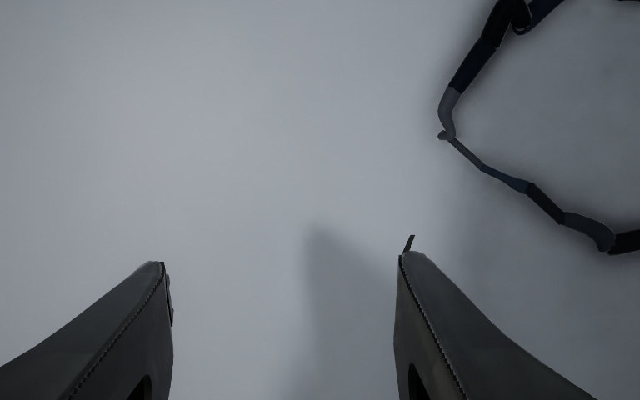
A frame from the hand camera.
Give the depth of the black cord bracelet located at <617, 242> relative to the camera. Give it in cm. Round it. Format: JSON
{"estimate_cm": 19}
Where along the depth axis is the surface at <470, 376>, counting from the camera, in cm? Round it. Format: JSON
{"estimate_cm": 7}
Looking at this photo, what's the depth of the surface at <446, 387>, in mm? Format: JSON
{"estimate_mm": 76}
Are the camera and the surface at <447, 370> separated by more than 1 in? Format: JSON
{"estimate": true}
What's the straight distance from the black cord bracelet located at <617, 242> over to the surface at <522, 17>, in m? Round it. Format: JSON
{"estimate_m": 0.07}
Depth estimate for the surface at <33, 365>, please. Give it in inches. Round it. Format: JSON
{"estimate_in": 3}
